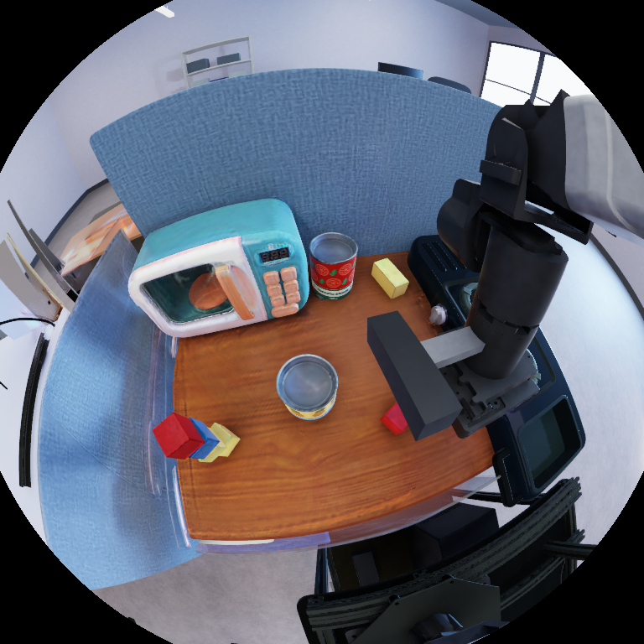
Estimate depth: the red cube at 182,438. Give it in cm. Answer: Approx. 16.0 centimeters.
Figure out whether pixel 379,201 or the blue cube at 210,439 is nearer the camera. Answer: The blue cube at 210,439.
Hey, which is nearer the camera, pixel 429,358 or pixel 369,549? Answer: Pixel 429,358.
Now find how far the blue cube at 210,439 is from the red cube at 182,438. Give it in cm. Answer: Approx. 3.7 centimeters.
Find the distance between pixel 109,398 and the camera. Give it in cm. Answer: Approx. 29.0 centimeters.
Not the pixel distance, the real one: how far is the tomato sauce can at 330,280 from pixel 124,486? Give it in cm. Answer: Approx. 48.1 centimeters.
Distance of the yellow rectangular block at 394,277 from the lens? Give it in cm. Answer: Approx. 36.6 centimeters.
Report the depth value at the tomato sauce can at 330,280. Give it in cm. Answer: Approx. 33.9 centimeters.
